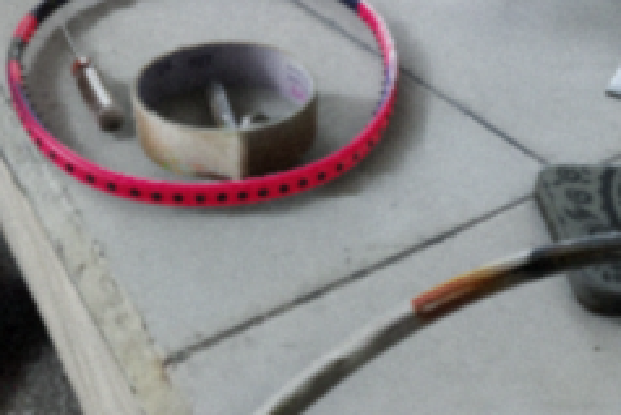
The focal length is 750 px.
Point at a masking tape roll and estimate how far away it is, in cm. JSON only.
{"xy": [183, 69], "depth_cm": 36.2}
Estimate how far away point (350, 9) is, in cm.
45.1
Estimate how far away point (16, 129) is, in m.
0.342
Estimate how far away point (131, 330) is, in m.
0.247
